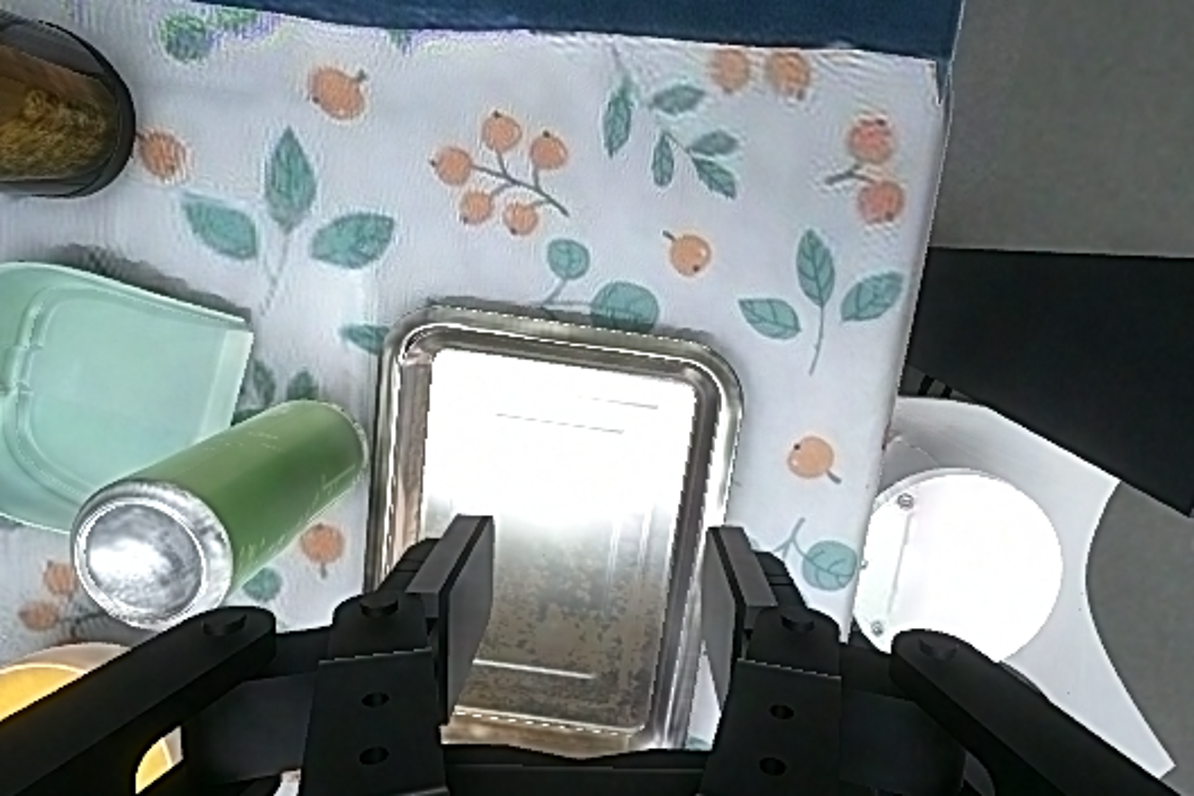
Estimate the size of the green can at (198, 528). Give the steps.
Physical size ≈ 13.9 cm
Opposite edges: (81, 583), (368, 449)
Apparent size = √((368 - 81)² + (583 - 449)²) = 317 px
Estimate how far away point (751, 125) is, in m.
0.374
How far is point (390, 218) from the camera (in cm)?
38.6
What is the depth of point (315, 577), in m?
0.426
